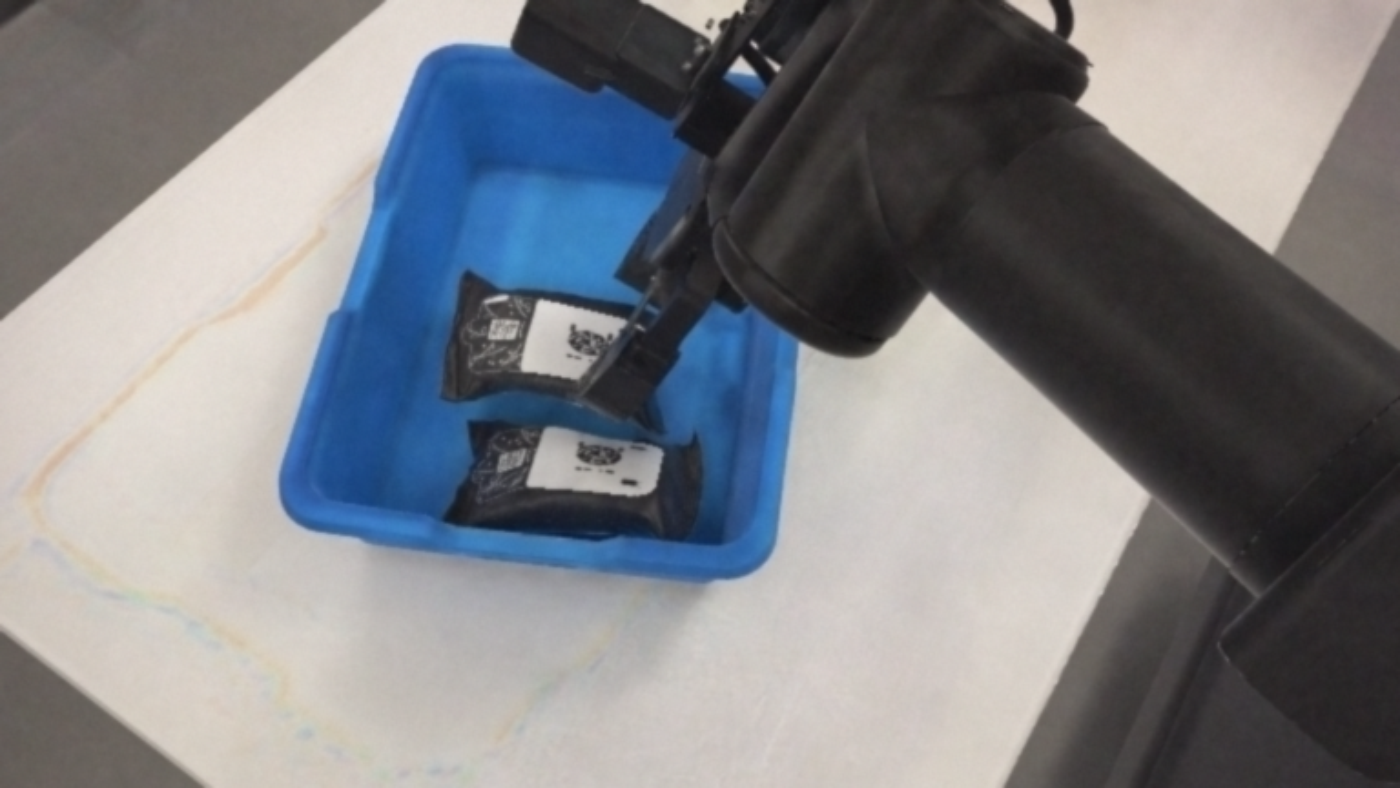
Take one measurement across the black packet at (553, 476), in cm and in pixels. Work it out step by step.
Real size ≈ 12.3 cm
Edges: (466, 471), (703, 486)
Apparent size = sqrt((703 - 466)^2 + (486 - 471)^2) = 237 px
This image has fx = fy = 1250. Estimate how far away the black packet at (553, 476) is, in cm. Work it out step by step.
Depth = focal length * real size / apparent size = 1250 * 12.3 / 237 = 64.9 cm
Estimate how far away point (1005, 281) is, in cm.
37.0
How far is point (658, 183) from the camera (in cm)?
79.2
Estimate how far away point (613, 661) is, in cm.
63.1
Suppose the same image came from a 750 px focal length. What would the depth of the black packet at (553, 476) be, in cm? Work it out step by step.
Depth = focal length * real size / apparent size = 750 * 12.3 / 237 = 38.9 cm
